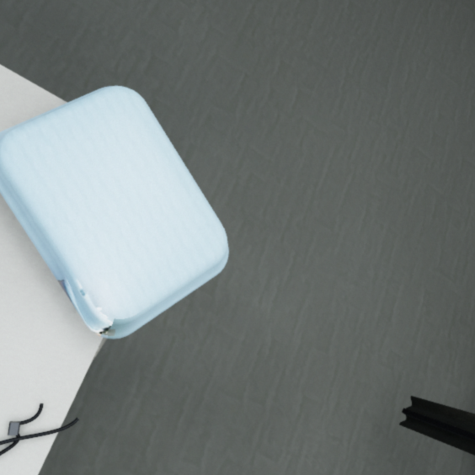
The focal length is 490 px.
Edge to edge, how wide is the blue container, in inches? around 10.4 inches
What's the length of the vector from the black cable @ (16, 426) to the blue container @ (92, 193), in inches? around 15.1 inches
